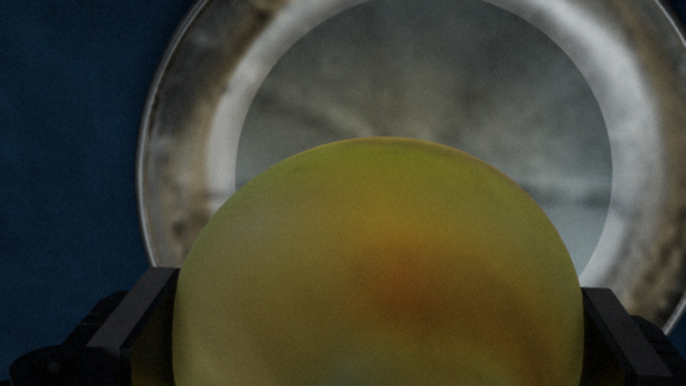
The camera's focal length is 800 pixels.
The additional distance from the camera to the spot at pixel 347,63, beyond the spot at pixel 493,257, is 7.3cm.
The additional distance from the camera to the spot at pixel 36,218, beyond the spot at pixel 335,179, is 8.0cm.
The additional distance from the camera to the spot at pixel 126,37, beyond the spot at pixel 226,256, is 6.7cm.
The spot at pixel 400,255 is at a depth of 11.9cm.
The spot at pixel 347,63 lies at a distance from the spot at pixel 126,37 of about 5.5cm.
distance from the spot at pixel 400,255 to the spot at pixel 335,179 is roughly 2.0cm
